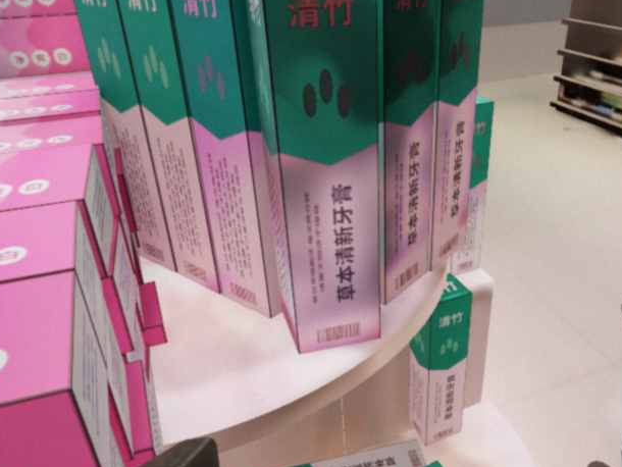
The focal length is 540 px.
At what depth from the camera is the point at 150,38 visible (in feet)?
1.05

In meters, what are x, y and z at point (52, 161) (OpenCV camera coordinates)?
(-0.115, -0.033, 0.260)

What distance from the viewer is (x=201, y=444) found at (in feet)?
0.28

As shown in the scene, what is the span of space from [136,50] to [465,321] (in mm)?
443

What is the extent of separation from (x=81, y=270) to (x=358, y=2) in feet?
0.52

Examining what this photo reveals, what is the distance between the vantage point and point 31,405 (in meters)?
0.14

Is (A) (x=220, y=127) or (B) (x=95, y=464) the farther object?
(A) (x=220, y=127)

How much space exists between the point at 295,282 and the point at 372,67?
4.84 inches

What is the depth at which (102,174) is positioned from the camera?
29.0 cm

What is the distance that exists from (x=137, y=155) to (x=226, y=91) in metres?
0.12

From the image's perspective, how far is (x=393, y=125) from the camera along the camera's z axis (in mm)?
308

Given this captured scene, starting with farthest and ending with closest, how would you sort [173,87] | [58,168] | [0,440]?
[173,87] > [58,168] > [0,440]

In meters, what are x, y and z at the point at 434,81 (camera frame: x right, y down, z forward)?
(0.077, -0.095, 0.327)

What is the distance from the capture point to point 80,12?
35.6 centimetres

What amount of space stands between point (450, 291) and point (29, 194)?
459mm

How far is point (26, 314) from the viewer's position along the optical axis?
163 millimetres

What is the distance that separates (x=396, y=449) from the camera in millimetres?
631

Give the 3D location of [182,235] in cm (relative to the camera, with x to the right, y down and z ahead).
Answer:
(-8.8, 0.0, 39.0)

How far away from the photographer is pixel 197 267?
39.5 cm

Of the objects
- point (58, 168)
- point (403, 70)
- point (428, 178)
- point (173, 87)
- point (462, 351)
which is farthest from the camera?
point (462, 351)

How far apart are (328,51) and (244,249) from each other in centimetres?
14.5

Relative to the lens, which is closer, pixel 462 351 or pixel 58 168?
pixel 58 168

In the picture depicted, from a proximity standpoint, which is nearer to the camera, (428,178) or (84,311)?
(84,311)
